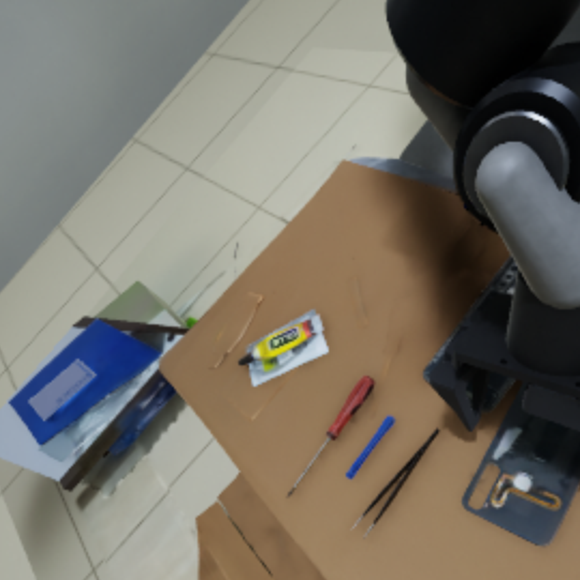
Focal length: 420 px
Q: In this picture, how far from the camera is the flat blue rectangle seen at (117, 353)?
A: about 864 mm
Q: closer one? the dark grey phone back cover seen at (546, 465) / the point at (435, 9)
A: the point at (435, 9)
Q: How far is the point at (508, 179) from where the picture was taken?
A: about 176 mm
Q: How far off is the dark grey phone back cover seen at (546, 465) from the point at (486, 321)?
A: about 142 mm
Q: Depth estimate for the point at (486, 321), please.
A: about 260 mm
